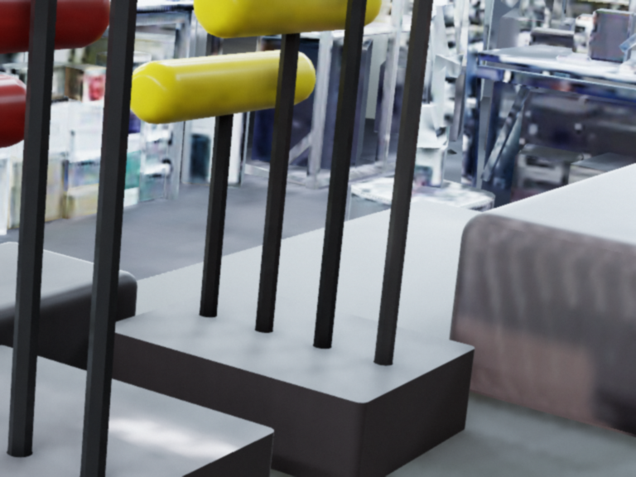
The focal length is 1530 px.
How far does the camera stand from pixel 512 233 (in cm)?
53.8

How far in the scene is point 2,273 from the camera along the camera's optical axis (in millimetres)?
502

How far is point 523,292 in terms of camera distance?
1.762 feet

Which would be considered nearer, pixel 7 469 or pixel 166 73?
pixel 7 469

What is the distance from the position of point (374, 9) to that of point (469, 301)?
0.364ft

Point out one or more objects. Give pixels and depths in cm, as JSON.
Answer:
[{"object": "yellow hex key", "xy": [287, 16], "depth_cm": 47.0}, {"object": "red hex key", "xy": [21, 411], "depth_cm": 37.2}]

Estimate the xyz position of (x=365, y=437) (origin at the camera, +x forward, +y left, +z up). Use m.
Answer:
(0.458, -0.014, -0.060)

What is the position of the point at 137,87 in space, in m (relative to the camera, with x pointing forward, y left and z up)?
(0.469, 0.055, 0.046)

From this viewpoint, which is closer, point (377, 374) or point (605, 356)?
point (377, 374)

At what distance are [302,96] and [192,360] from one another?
0.11 m

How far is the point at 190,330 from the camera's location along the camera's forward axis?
1.660 ft

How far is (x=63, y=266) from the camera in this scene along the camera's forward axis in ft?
1.70

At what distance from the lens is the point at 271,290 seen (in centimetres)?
50.9

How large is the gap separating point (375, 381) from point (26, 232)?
149 mm

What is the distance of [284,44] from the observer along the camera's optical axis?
49.1 centimetres

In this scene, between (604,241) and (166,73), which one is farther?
(604,241)

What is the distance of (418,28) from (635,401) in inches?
6.04

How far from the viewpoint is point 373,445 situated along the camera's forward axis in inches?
18.26
